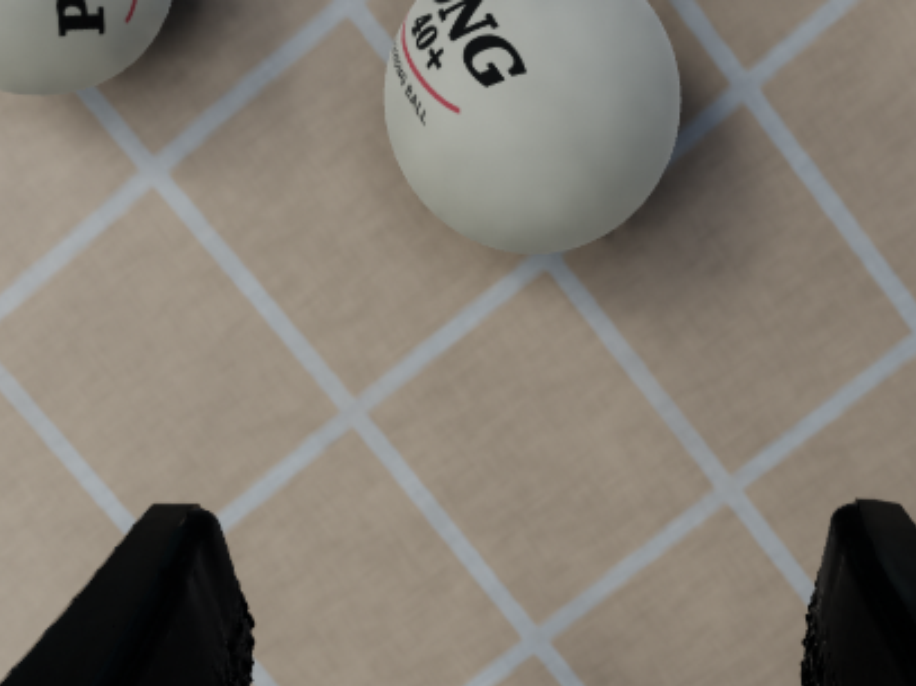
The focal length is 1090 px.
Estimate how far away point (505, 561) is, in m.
0.18
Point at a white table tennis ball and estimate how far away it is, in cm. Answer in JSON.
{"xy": [532, 91], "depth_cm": 12.9}
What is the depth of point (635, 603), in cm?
17.8
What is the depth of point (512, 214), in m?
0.14
